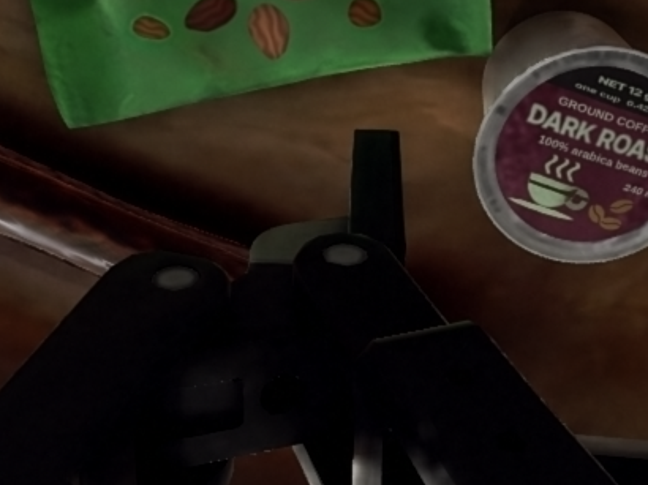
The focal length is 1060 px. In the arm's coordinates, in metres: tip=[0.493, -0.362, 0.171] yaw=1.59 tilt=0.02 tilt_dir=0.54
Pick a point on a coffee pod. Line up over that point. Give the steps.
Coffee pod: pixel (636, 125)
Where the gripper would land: (482, 3)
Offset right in the picture ≈ 0.028 m
Offset up in the picture ≈ -0.012 m
Picture right, in the arm's axes = (cos(yaw), sin(yaw)) = (cos(1.59), sin(1.59)) = (-0.019, 1.000)
Picture up, in the arm's axes = (-sin(yaw), cos(yaw)) = (-1.000, -0.019)
Move = offset right × picture right + offset up × picture up = 0.028 × (-0.019, 1.000) + (-0.012) × (-1.000, -0.019) = (0.011, 0.028) m
Target = tip + move = (0.493, -0.362) + (0.011, 0.028) = (0.504, -0.334) m
Length of the move = √(0.011² + 0.028²) = 0.030 m
Lined up before the move (within 0.02 m)? 0.030 ≥ 0.02, so no
